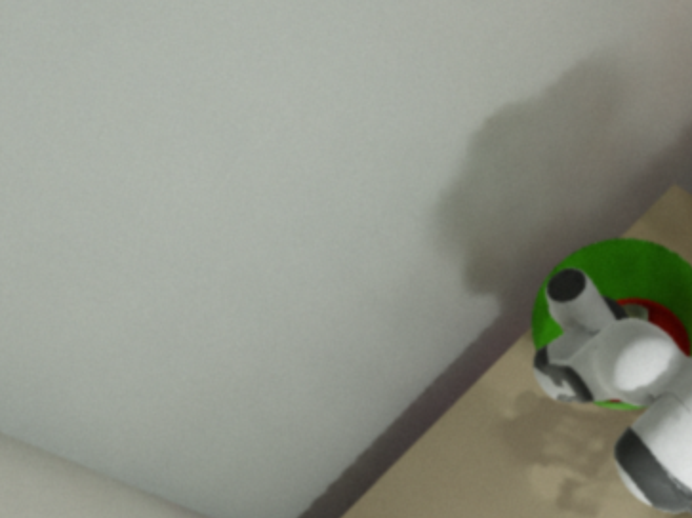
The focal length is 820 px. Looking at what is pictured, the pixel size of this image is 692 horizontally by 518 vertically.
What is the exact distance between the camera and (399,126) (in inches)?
55.79

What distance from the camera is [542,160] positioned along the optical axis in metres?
1.724

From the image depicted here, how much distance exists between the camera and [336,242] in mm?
1496

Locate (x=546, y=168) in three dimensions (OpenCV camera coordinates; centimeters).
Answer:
(44.5, -20.2, 174.8)

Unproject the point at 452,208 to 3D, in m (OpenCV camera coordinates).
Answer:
(0.221, -0.106, 1.636)

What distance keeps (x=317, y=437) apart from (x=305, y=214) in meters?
0.608

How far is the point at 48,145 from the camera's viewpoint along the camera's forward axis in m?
1.084

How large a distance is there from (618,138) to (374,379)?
0.795 m

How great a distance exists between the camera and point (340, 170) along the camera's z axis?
1.397 meters

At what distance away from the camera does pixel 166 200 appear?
1235 millimetres

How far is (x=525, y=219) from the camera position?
1814mm

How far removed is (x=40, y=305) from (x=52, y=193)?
0.598ft

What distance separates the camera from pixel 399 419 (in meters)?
1.977

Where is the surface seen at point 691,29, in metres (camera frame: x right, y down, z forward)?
(0.804, -0.535, 1.773)

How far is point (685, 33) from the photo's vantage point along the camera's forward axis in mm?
1769
